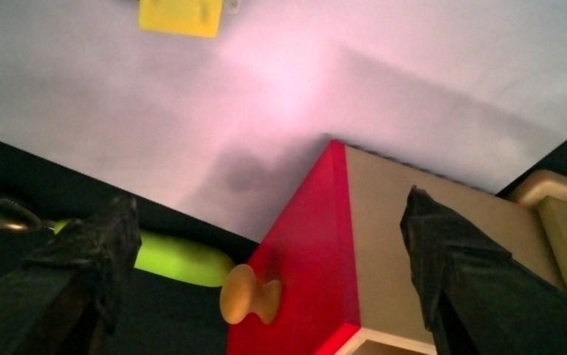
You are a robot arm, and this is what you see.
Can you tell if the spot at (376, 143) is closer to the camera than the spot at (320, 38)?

no

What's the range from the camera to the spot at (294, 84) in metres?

0.234 meters

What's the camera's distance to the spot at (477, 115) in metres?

0.244 meters

